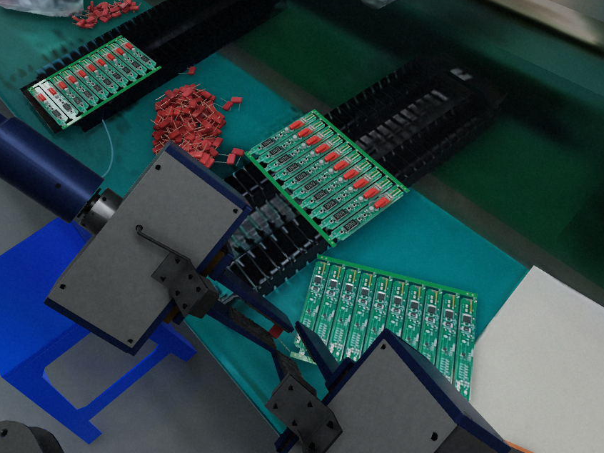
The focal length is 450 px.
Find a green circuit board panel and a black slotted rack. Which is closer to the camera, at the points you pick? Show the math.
Green circuit board panel: at (465, 354), depth ≈ 43.7 cm
Black slotted rack: at (435, 121), depth ≈ 57.9 cm
Comparison: 43.7 < 57.9
Closer: green circuit board panel
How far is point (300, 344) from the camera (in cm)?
45.8
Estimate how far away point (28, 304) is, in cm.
84.5
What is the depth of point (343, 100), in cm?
66.1
